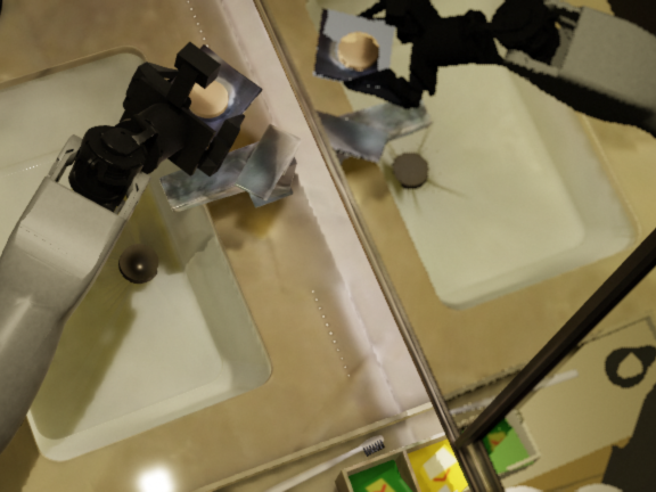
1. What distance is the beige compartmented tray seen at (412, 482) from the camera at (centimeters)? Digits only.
162
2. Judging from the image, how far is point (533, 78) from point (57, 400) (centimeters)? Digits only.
98
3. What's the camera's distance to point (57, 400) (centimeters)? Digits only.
182
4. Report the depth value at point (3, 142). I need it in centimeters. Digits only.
188
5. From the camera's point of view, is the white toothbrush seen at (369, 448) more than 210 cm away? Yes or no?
no
